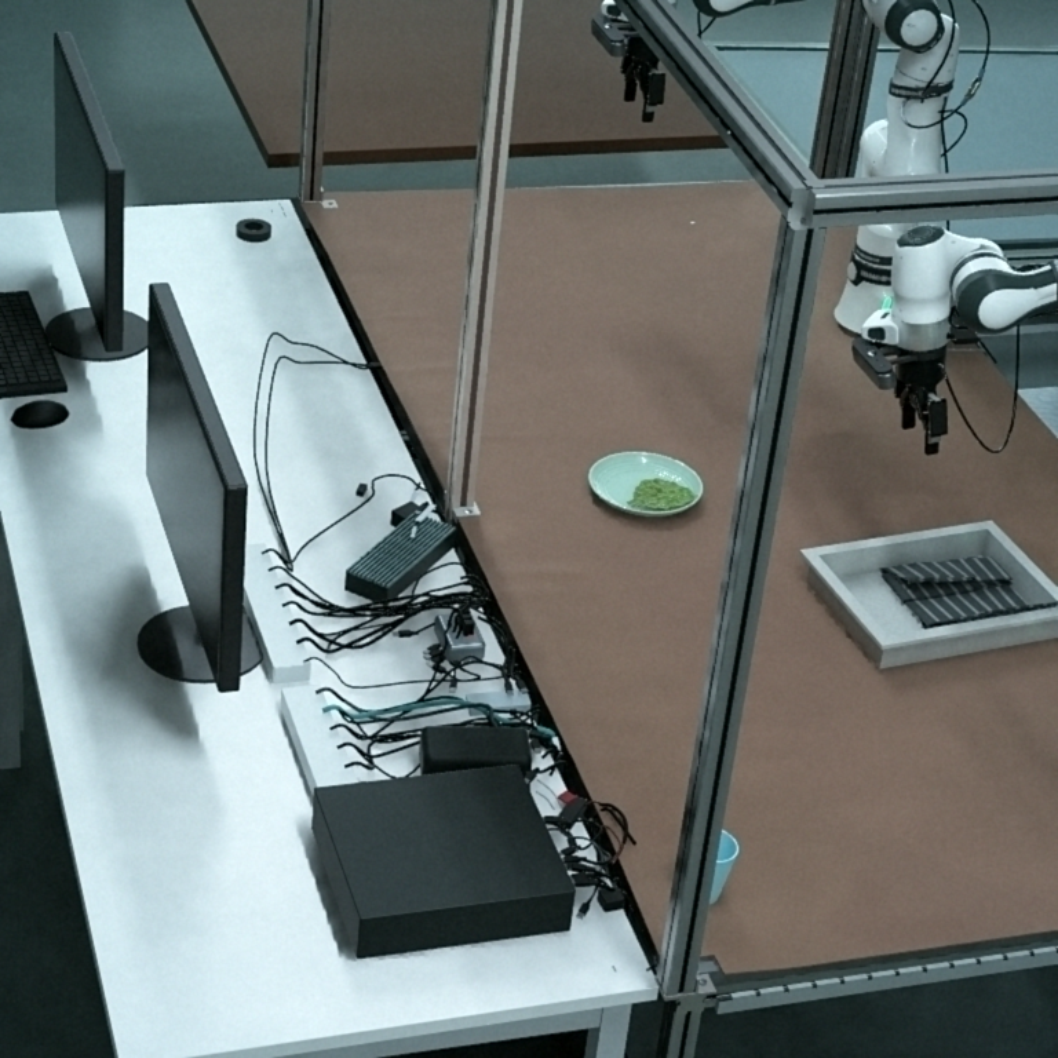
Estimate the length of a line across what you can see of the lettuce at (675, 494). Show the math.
True span ≈ 11.1 cm
Endpoints: (635, 491), (698, 496)
Span in the image = sqrt((698 - 635)^2 + (496 - 491)^2) = 63 px
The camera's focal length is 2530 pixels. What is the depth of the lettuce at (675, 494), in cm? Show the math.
Distance from the camera = focal length * true span / span in the image = 2530 * 11.1 / 63 = 445.8 cm
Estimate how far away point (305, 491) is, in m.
4.33
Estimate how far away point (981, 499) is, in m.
4.50
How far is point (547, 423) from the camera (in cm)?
458.4
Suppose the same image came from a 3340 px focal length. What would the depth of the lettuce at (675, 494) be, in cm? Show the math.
Distance from the camera = focal length * true span / span in the image = 3340 * 11.1 / 63 = 588.5 cm
